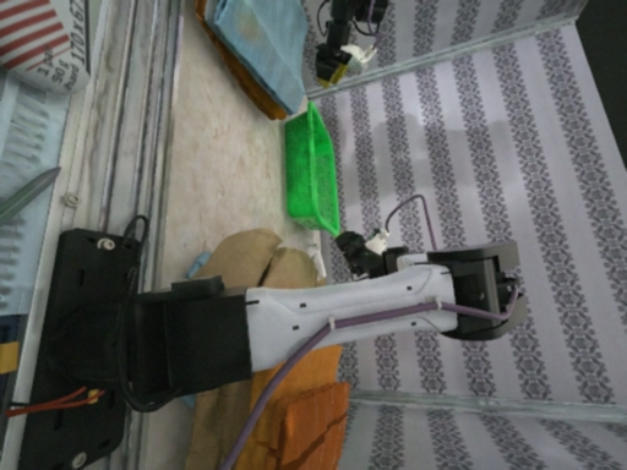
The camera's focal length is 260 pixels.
camera depth of the green basket @ (303, 207) = 69.2 cm.
camera depth of the blue folded cloth @ (261, 29) = 46.5 cm.
camera depth of point (257, 388) = 31.0 cm.
camera depth of point (172, 296) = 20.4 cm.
camera depth of point (273, 160) = 68.2 cm.
camera depth of point (327, 333) = 21.4 cm.
